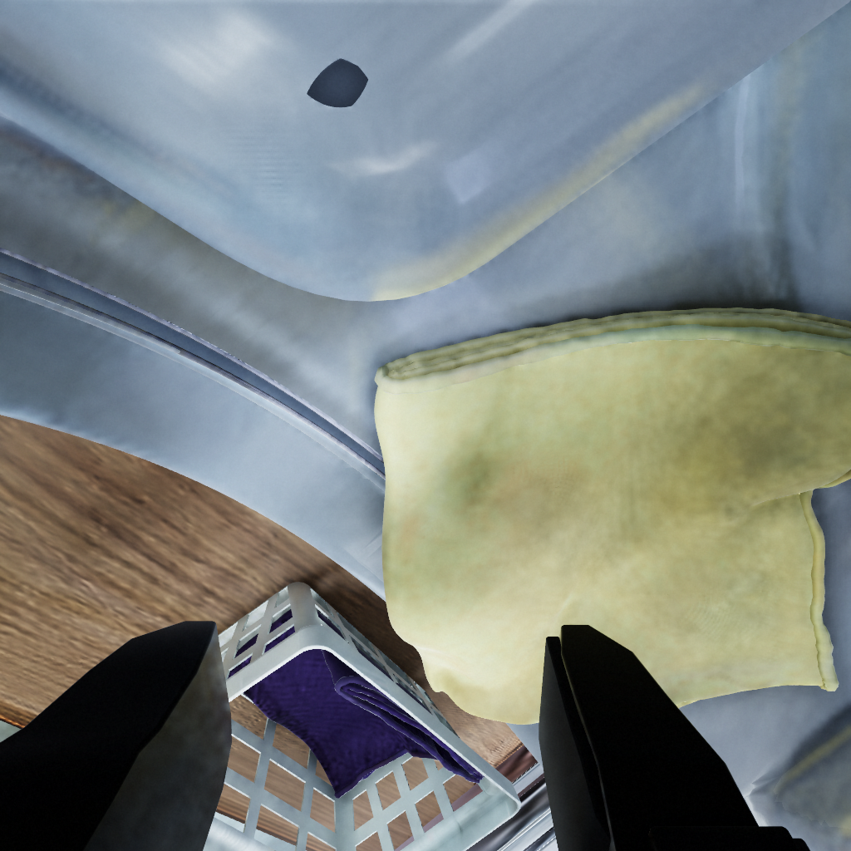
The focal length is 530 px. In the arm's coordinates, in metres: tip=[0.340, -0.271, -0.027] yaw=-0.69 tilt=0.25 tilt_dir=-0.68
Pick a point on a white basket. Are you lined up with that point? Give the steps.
White basket: at (500, 792)
Spot straight below the gripper: (353, 506)
Gap right in the image: about 0.063 m
Gap up in the image: about -0.180 m
Image right, in the arm's axes = (cos(yaw), sin(yaw)) = (cos(-0.69), sin(-0.69)) = (0.771, -0.637)
Image up, in the arm's axes = (-sin(yaw), cos(yaw)) = (0.637, 0.771)
Move = gap right * image right + gap up * image up = 0.063 * (0.771, -0.637) + (-0.180) * (0.637, 0.771) = (-0.066, -0.179) m
New position = tip + move = (0.340, -0.271) + (-0.066, -0.179) = (0.274, -0.450) m
Distance to move = sqrt((-0.066)^2 + (-0.179)^2) = 0.191 m
Lined up (within 0.02 m)? 0.191 >= 0.02, so no
